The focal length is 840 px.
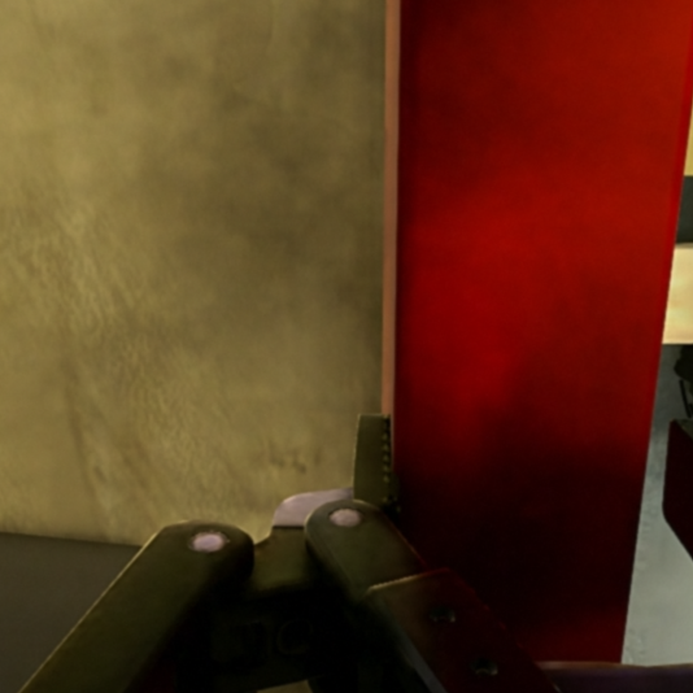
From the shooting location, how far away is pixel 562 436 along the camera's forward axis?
0.439 ft

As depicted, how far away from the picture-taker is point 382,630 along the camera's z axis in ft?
0.31

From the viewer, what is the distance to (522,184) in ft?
0.39

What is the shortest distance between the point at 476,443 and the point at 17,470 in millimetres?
290

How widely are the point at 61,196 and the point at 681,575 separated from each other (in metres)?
1.32

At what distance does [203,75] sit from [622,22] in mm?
236

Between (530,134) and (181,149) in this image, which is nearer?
(530,134)

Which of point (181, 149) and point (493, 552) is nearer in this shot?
point (493, 552)

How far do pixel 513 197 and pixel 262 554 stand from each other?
0.06 meters

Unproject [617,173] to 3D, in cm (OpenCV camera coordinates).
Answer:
(3.9, -2.5, 11.7)

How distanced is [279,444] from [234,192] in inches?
4.28

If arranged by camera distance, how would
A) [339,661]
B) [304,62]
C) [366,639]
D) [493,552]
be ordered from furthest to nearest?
[304,62] → [493,552] → [339,661] → [366,639]

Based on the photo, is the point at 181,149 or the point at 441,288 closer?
the point at 441,288

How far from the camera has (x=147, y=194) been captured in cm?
33.4

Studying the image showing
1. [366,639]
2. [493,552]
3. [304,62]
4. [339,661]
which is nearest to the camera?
[366,639]

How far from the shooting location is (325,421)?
361 mm

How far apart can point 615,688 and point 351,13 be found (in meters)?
0.27

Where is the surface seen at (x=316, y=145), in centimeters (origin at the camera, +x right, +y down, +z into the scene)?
(-1.2, -7.8, 32.5)

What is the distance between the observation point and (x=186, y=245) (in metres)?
0.34

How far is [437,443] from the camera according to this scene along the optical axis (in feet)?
0.44

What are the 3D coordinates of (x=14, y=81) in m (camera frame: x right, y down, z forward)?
(-0.126, -0.101, 0.322)

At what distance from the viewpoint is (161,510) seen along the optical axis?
377mm

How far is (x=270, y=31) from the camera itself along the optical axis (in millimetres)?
312
